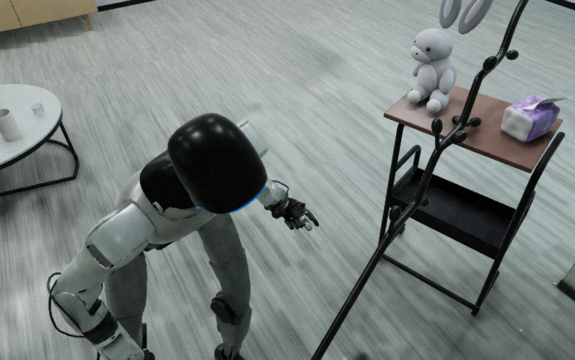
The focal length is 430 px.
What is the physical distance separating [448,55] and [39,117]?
1.860 m

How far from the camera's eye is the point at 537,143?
3.979 ft

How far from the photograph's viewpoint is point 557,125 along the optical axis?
127.4 cm

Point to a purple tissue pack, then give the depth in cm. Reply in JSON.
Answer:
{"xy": [534, 124], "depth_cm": 116.7}

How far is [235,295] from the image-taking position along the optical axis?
1207 mm

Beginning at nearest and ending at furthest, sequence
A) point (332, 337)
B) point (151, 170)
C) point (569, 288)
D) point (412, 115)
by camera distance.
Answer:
point (151, 170)
point (332, 337)
point (412, 115)
point (569, 288)

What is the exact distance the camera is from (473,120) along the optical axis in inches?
48.80

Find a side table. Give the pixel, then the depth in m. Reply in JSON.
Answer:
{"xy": [495, 226], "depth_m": 1.525}

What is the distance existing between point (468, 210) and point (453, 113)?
0.430 metres

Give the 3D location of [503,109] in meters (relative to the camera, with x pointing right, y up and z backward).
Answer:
(0.671, 0.220, -1.347)

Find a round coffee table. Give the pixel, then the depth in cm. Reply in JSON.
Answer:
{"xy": [13, 95], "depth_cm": 225.7}

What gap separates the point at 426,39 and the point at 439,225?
2.039 feet

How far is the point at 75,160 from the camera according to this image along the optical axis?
93.88 inches

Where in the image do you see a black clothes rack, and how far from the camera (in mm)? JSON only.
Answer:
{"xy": [454, 136], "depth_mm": 1107}

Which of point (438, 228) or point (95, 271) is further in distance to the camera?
point (438, 228)

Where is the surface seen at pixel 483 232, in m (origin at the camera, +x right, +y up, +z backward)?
(0.680, -0.181, -1.506)

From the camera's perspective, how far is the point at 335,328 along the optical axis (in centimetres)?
107.9

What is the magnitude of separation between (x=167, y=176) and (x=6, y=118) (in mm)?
1590

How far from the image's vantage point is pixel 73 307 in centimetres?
77.5

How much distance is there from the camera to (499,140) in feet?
4.027

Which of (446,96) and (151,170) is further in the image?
(446,96)
